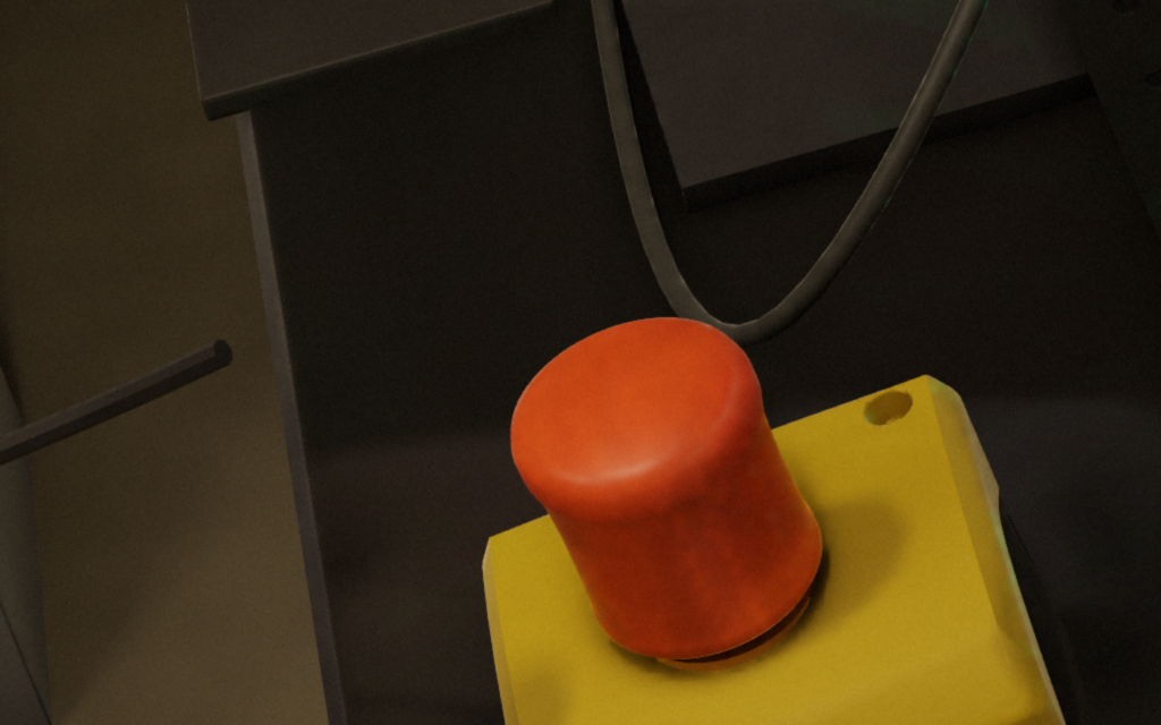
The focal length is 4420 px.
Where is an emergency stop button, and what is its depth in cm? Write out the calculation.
Pixel: (653, 467)
Edge pixels: (593, 334), (747, 642)
Apparent span = √((747 - 593)² + (642 - 334)²) = 344 px
Physical span ≈ 5.1 cm
Depth = focal length × physical span / apparent span = 4420 × 5.1 / 344 = 65.5 cm
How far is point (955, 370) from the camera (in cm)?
78.8
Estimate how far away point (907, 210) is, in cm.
82.6
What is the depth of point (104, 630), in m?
2.032
